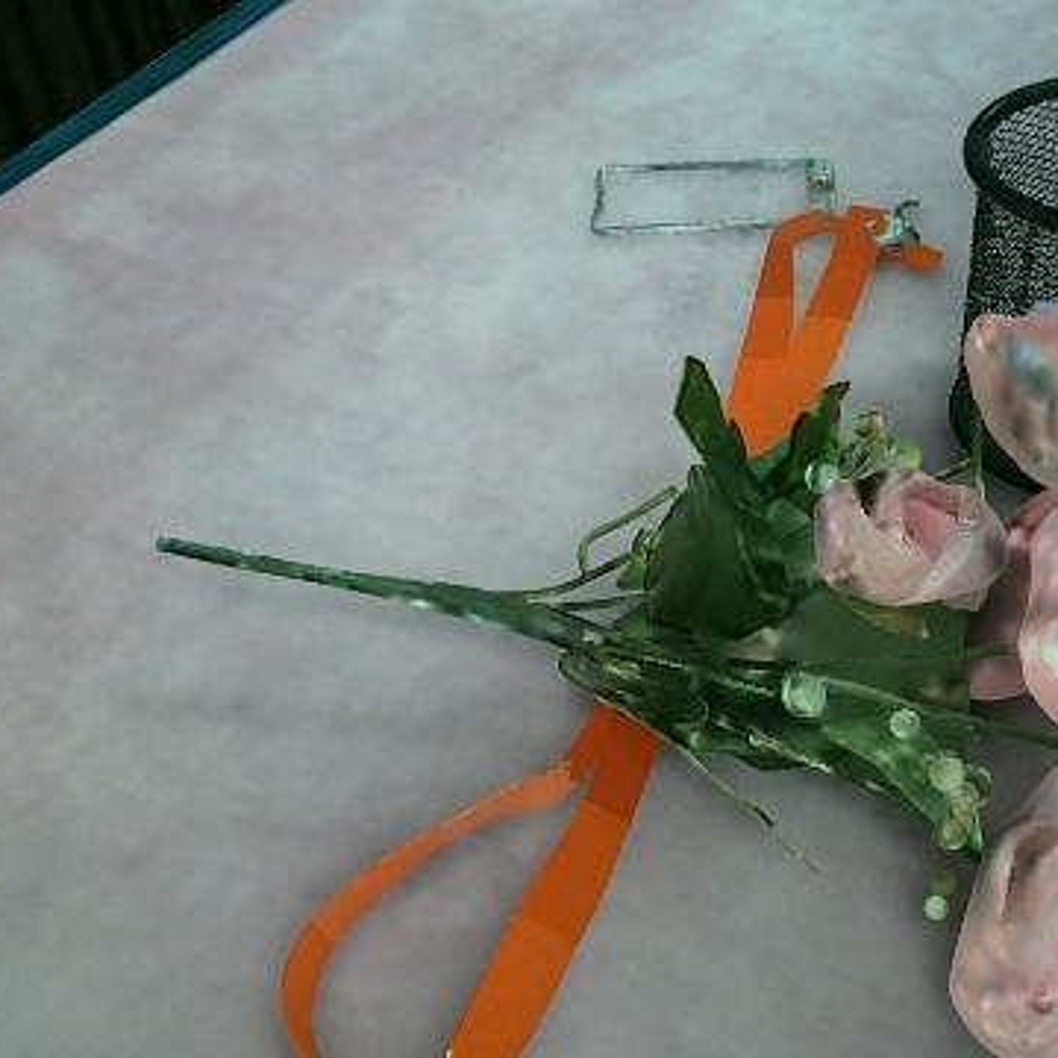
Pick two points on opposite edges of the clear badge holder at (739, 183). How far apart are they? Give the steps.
Physical size ~ 9.6 cm
Opposite edges: (594, 199), (834, 192)
Size in the image = sqrt((834 - 594)**2 + (199 - 192)**2) = 240 px
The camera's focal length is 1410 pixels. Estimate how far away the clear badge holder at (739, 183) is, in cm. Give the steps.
Depth = focal length * physical size / size in the image = 1410 * 9.6 / 240 = 56.4 cm
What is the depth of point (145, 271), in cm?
55.7
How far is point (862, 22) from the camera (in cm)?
67.5
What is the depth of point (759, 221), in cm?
54.5
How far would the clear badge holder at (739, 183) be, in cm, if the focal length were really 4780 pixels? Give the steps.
Depth = focal length * physical size / size in the image = 4780 * 9.6 / 240 = 191.2 cm
